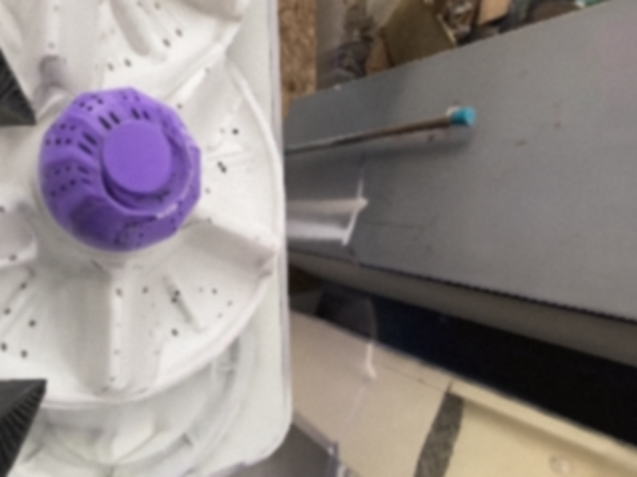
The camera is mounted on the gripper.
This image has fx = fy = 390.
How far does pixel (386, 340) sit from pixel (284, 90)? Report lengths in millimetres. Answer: 792
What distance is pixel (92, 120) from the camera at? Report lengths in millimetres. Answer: 177
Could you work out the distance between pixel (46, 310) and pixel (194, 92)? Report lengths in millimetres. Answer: 186
